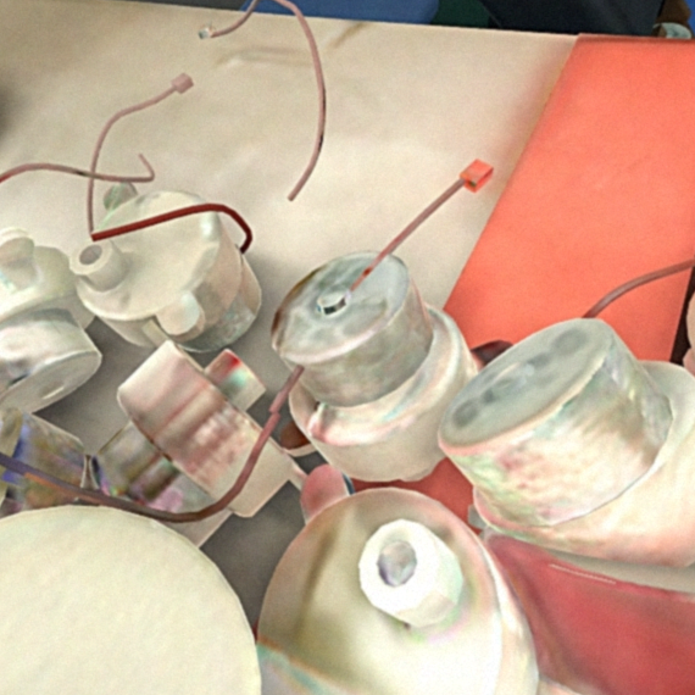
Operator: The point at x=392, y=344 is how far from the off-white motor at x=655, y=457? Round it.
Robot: ~3 cm
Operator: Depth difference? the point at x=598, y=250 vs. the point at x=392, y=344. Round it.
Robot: I'd say 3 cm.
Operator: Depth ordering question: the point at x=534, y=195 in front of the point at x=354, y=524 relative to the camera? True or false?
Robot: False.
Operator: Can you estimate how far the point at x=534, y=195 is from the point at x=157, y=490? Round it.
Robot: About 10 cm apart.
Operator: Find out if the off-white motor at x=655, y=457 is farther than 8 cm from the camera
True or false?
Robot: False.
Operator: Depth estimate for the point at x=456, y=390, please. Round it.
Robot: Its depth is about 8 cm.
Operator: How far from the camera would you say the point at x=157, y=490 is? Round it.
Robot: Around 8 cm.
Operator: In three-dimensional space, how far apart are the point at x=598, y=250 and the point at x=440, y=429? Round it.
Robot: About 6 cm, straight-line.
